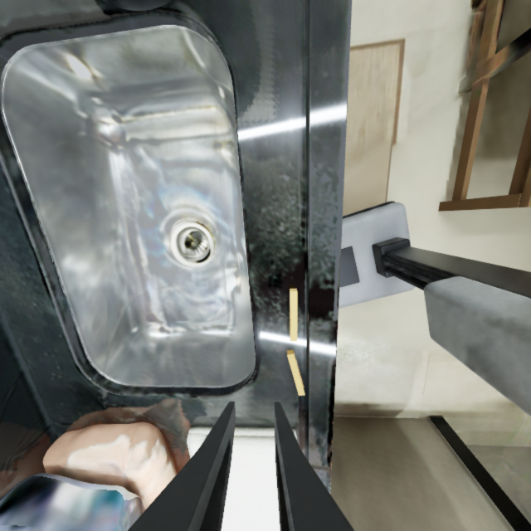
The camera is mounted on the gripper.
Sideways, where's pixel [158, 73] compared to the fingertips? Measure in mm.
Left 158 millimeters
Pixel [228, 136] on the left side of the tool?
Yes
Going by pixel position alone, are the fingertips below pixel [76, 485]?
No
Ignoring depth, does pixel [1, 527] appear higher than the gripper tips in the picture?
No
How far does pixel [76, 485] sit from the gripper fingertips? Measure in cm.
Approximately 44.7 centimeters
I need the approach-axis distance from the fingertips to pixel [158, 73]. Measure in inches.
Approximately 9.8 inches
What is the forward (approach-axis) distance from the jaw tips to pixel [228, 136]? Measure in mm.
Approximately 322 millimeters
